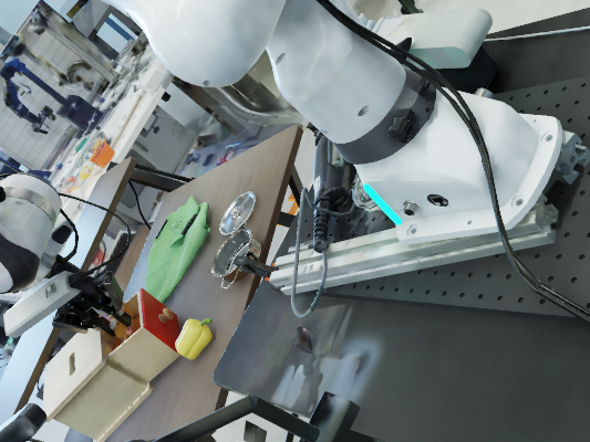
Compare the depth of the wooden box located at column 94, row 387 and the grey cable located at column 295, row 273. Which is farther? The wooden box.
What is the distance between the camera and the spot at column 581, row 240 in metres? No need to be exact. 0.72 m.
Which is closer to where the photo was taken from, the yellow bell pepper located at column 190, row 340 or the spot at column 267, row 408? The spot at column 267, row 408.
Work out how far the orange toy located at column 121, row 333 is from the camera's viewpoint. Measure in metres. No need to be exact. 1.25 m.
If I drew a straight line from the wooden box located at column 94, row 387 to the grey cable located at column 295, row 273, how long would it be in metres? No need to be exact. 0.50 m.
